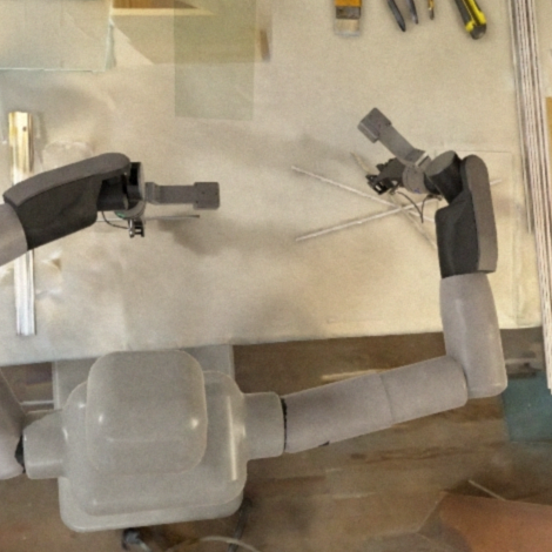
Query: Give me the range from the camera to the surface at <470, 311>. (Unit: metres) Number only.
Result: 1.27
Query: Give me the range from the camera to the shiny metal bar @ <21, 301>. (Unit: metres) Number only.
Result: 1.50
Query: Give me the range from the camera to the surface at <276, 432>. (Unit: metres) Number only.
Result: 1.22
